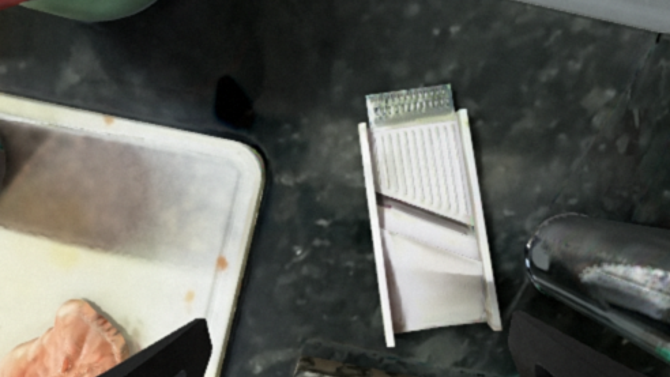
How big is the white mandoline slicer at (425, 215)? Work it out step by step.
Real size ~ 19.3 cm
Edge pixels: (406, 90), (442, 326)
Size in the image = sqrt((442 - 406)**2 + (326 - 90)**2) = 239 px
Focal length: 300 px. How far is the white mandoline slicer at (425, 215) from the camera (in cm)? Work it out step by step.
Depth = focal length * real size / size in the image = 300 * 19.3 / 239 = 24.2 cm
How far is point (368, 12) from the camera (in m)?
0.25
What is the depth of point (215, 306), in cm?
24.2
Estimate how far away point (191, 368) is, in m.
0.09
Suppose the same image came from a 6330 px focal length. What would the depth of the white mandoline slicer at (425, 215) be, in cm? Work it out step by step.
Depth = focal length * real size / size in the image = 6330 * 19.3 / 239 = 511.2 cm
